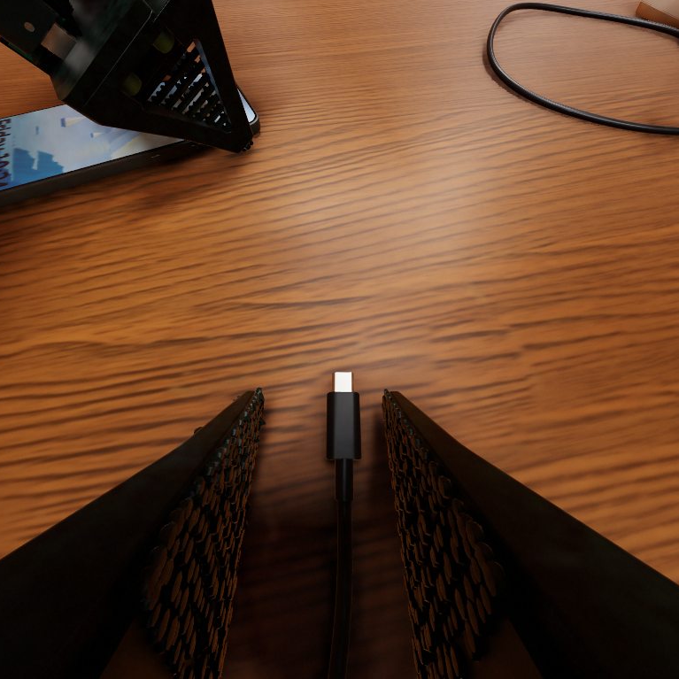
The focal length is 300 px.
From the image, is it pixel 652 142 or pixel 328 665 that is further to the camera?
pixel 652 142

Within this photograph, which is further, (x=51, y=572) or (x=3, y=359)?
(x=3, y=359)

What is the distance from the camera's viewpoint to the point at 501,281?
139 mm

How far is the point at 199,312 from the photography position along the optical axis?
0.422ft

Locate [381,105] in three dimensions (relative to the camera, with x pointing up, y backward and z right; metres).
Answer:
(0.166, -0.186, 0.029)

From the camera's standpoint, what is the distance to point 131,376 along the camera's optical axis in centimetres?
11.9

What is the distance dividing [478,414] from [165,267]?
0.148 metres

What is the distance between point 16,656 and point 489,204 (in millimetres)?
197

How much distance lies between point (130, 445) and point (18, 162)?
0.562 feet

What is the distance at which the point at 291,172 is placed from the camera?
16.1 cm

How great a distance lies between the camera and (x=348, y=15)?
0.774ft

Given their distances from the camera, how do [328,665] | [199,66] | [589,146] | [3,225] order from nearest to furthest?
[328,665]
[199,66]
[3,225]
[589,146]

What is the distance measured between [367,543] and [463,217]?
0.147 m

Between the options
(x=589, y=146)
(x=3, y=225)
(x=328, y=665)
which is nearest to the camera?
(x=328, y=665)

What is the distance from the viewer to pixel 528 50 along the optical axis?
0.719ft

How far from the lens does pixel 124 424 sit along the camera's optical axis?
11.3cm

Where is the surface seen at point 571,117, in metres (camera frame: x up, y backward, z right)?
(0.155, -0.187, 0.157)

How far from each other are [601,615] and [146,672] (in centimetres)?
5.2

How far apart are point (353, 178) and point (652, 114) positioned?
8.57 inches

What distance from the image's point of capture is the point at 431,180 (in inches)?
6.36

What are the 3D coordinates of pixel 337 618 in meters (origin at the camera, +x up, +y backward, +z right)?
(-0.072, -0.095, -0.001)

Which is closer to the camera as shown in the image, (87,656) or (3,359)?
(87,656)

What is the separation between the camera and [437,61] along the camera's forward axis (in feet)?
0.687
